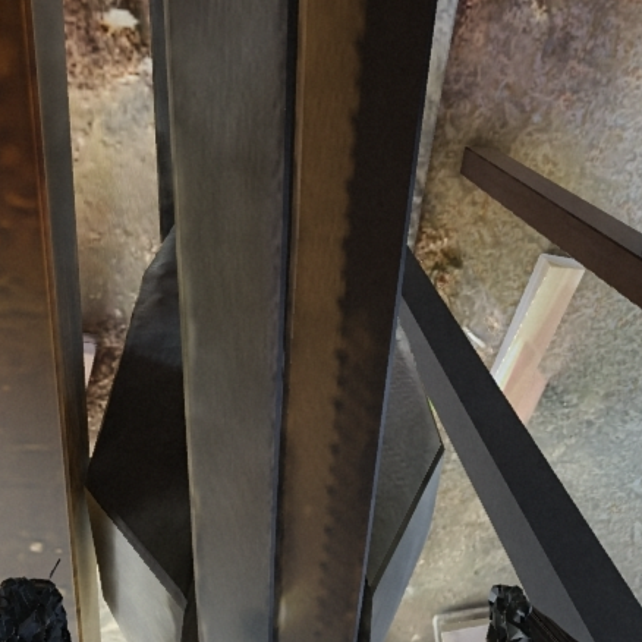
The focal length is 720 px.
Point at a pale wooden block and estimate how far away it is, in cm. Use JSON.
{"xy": [524, 339], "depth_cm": 112.6}
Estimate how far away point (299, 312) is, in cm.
11.8
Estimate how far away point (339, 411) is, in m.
0.128
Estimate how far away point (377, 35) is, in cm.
9.9
